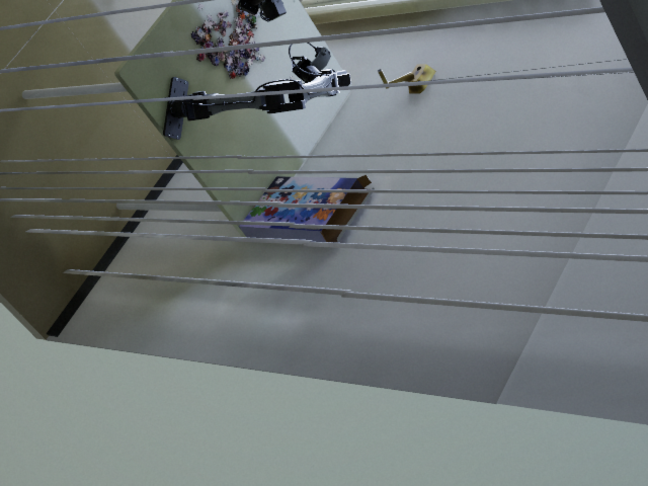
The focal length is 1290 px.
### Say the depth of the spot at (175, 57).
That's 426 cm.

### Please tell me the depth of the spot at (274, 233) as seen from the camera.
Approximately 440 cm.

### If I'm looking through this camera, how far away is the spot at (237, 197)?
The spot at (237, 197) sits about 448 cm away.

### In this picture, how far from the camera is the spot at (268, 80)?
Estimated at 458 cm.

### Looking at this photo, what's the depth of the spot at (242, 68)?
The camera is 448 cm from the spot at (242, 68).

